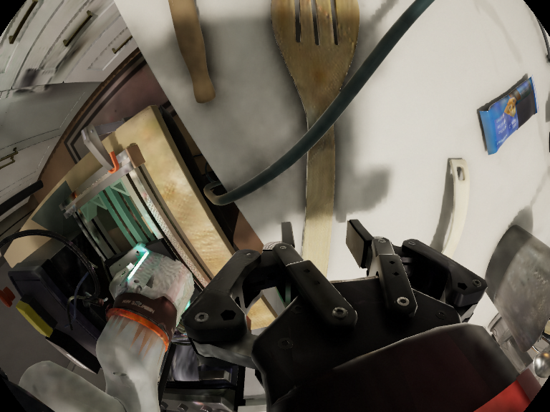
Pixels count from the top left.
How far does pixel (359, 307) lie from the point of view of this shot? A rough figure will do. Reply in plain English.
It's roughly 0.07 m from the lens.
For this image, determine the depth of the dark cord located at (324, 126). A rough figure will do. Reply in plain English.
Somewhere near 0.12 m.
distance from camera to the cream serving spoon located at (462, 197)? A rough figure will do. Reply in plain English.
Roughly 0.16 m from the viewpoint.
Pixel (109, 277) and the white kitchen cabinet panel located at (42, 110): which one is nearer to the camera? Reply in plain English.
Pixel (109, 277) is closest.
Find how much deeper pixel (190, 294) is than pixel (261, 121) in this image. A rough figure will do. Reply in plain English.
Roughly 0.26 m.
